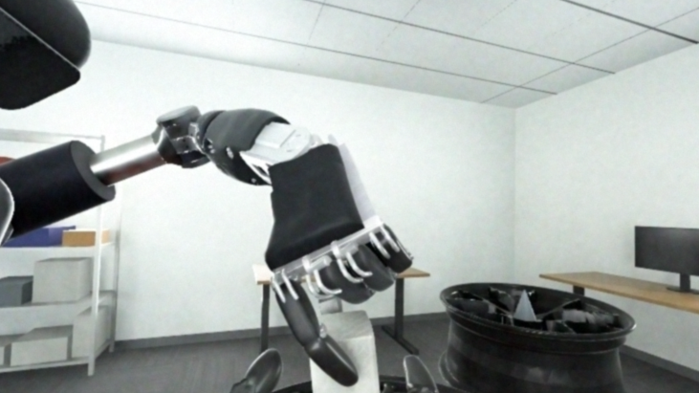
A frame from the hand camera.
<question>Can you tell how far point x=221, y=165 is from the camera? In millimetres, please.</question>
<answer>361 millimetres.</answer>
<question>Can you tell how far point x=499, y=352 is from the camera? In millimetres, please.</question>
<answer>724 millimetres.</answer>
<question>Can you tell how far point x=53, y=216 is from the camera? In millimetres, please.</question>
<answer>384 millimetres.</answer>
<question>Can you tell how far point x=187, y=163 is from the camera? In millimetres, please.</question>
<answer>448 millimetres.</answer>
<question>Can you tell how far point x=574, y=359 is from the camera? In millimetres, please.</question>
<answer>671 millimetres.</answer>
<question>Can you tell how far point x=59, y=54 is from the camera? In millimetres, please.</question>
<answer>238 millimetres.</answer>
